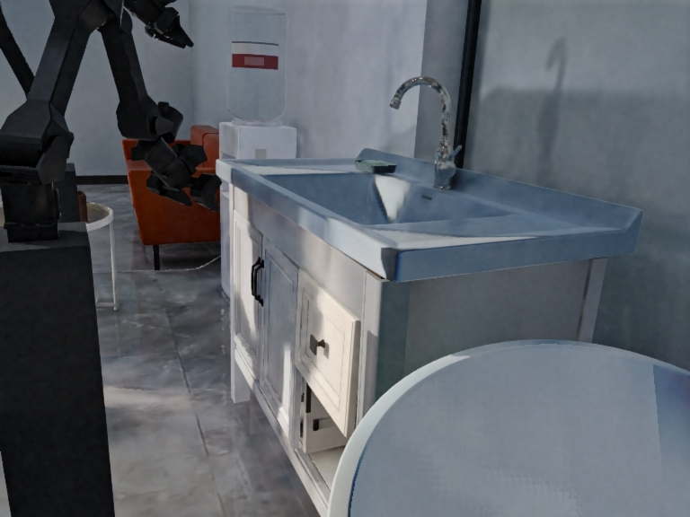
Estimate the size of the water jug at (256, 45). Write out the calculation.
Actual span ~ 46.7 cm
Opposite edges: (256, 5), (256, 121)
Span in the image = 121 - 5 = 116 px
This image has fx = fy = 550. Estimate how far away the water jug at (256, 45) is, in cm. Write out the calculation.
Depth = focal length * actual span / span in the image = 550 * 46.7 / 116 = 221.4 cm
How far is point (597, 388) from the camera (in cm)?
75.8
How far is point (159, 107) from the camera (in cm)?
111.7
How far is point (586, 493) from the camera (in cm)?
74.3
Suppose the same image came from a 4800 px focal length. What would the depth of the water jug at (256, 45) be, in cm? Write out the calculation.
Depth = focal length * actual span / span in the image = 4800 * 46.7 / 116 = 1932.4 cm
